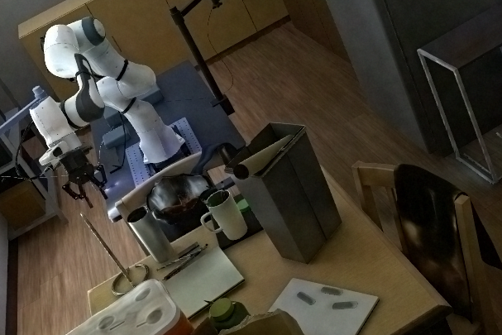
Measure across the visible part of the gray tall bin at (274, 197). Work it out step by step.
Physical span ≈ 38.0 cm
Edges: (256, 135), (326, 240)
Span in the image = sqrt((326 - 256)^2 + (240 - 135)^2) = 126 px
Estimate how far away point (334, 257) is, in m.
2.047
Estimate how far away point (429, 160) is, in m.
3.586
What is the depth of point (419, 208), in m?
2.063
